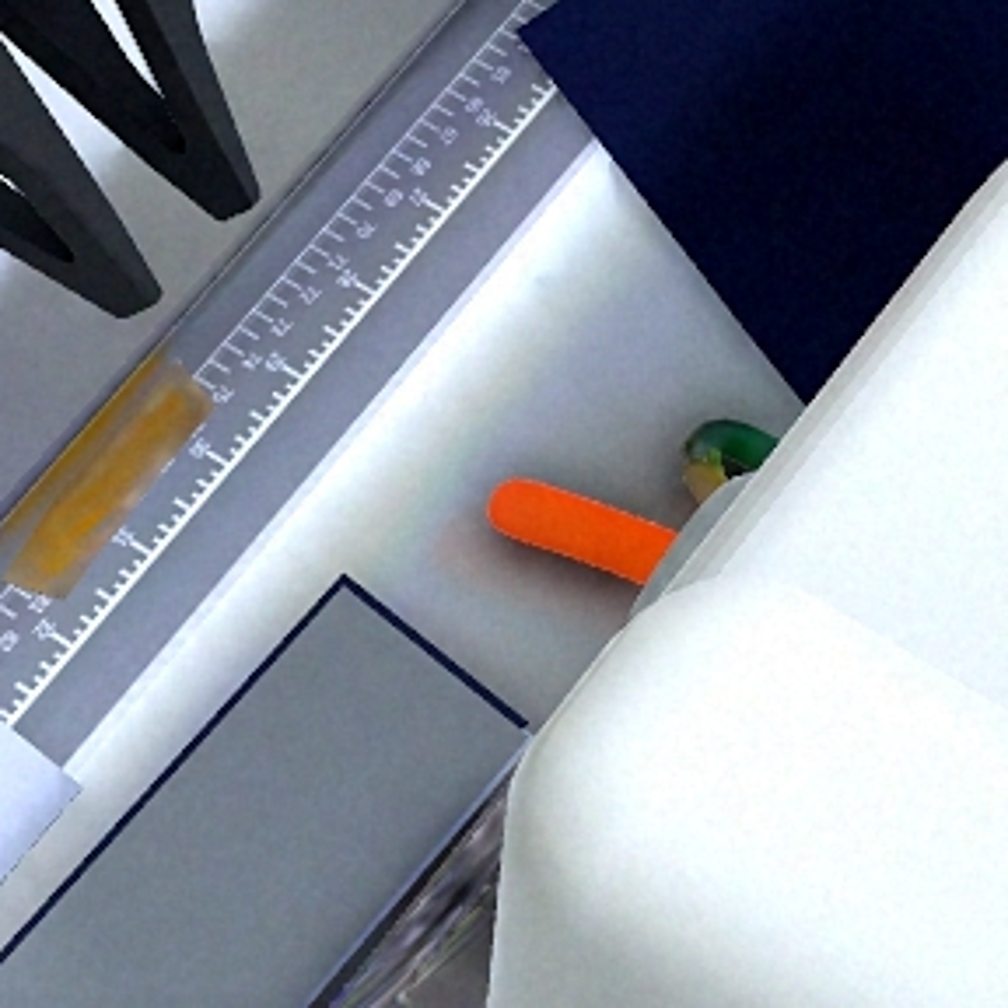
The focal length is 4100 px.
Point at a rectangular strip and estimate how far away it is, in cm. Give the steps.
Pixel: (348, 796)
Endpoints: (151, 784), (342, 957)
Apparent size = √((342 - 151)² + (957 - 784)²) = 258 px
Real size ≈ 5.0 cm
Distance = focal length × real size / apparent size = 4100 × 5.0 / 258 = 79.5 cm
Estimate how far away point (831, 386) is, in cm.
55.3
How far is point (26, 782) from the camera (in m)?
0.764
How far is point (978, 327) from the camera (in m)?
0.551
